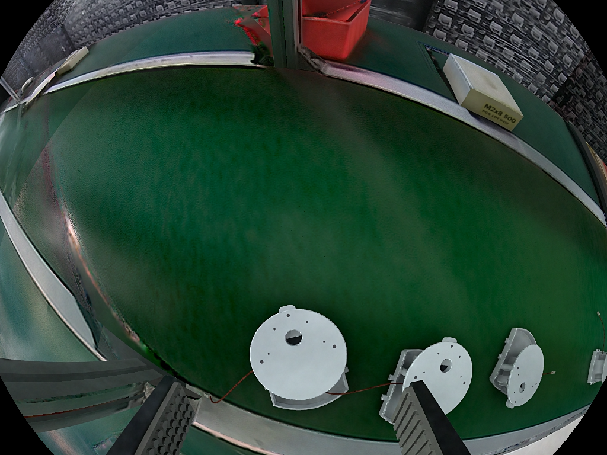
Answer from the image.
Of the white plastic housing near column 304, row 367 and the cream rectangular block near column 483, row 101, the one the claw is nearest to is the white plastic housing.
To be level with point column 355, row 337, the gripper must still advance 0.09 m.
Counting only the direction the gripper points, point column 347, row 32 is ahead of the jaw tips by 0.25 m.
Aligning the TCP with point column 347, row 32 requires a shift to the right.
The straight-line distance between the gripper tips and point column 219, row 291 is 0.13 m.
Taken left-right from the claw, point column 355, row 337 is located 0.05 m to the right.
